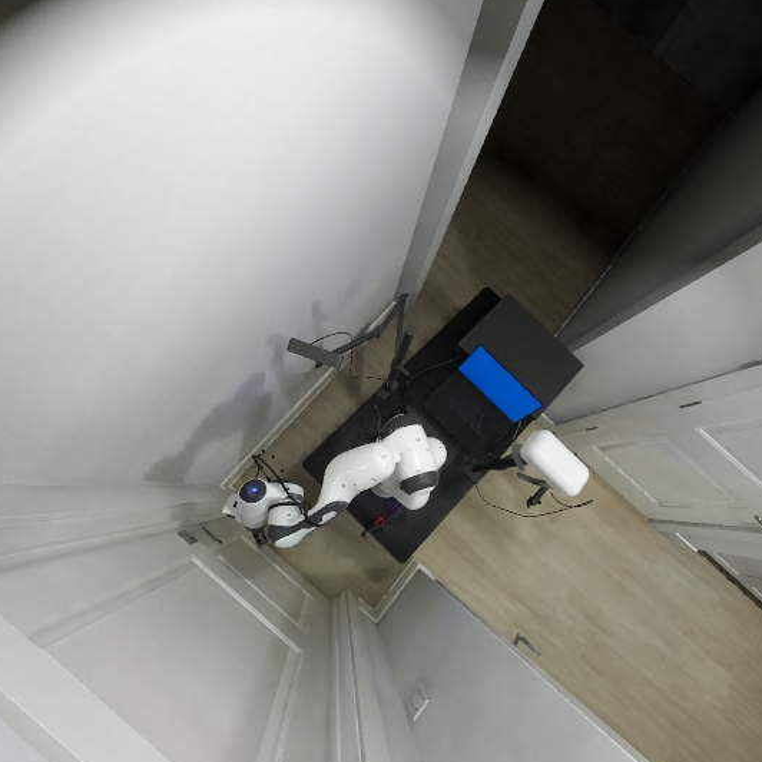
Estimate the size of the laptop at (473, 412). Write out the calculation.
Real size: about 37.5 cm
Edges: (451, 435), (512, 374)
Size in pixels = sqrt((512 - 451)^2 + (435 - 374)^2) = 86 px
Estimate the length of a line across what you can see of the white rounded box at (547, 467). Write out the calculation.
Real size: about 20.7 cm
Edges: (519, 441), (577, 494)
Size in pixels = sqrt((577 - 519)^2 + (494 - 441)^2) = 79 px
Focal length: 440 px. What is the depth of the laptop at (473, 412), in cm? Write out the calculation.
Depth = focal length * real size / size in pixels = 440 * 37.5 / 86 = 191.9 cm
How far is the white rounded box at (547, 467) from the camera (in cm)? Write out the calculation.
Depth = focal length * real size / size in pixels = 440 * 20.7 / 79 = 115.3 cm
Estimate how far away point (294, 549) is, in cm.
248.5
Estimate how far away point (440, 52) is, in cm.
105.6
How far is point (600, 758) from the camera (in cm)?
73.1
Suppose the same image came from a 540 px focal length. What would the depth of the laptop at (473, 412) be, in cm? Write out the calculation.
Depth = focal length * real size / size in pixels = 540 * 37.5 / 86 = 235.5 cm
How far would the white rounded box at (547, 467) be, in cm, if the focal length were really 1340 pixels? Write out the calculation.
Depth = focal length * real size / size in pixels = 1340 * 20.7 / 79 = 351.1 cm
